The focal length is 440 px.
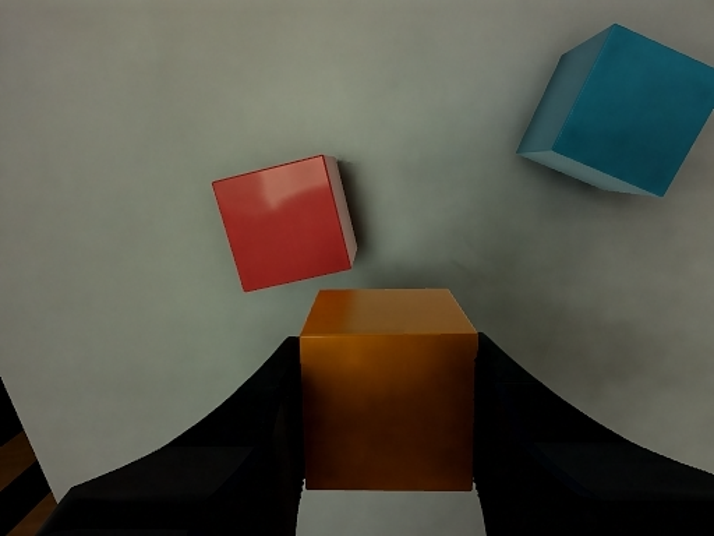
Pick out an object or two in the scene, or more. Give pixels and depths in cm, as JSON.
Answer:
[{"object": "blue block", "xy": [607, 92], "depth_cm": 13.8}, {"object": "red block", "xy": [311, 222], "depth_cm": 15.2}, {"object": "orange block", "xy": [378, 380], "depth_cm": 10.0}]

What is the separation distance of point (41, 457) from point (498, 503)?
0.799 feet

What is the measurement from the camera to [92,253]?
0.201 metres

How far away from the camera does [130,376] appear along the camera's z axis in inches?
8.44

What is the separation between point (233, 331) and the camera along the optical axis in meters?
0.206

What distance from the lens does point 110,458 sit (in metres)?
0.226

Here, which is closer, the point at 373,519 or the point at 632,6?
the point at 632,6

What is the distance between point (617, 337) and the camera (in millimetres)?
197

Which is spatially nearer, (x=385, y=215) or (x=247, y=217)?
(x=247, y=217)

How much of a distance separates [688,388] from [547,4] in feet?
0.575

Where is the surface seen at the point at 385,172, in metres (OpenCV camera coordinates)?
(0.012, -0.040, 0.186)

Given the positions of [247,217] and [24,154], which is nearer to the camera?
[247,217]

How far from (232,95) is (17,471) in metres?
1.392

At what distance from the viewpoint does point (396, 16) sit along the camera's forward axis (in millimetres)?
172

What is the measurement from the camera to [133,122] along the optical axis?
0.613ft

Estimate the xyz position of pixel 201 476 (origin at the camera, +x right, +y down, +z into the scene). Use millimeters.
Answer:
(-22, 29, 62)

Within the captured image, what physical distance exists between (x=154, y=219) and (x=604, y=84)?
0.180 meters

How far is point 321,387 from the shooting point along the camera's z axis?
10.1 cm
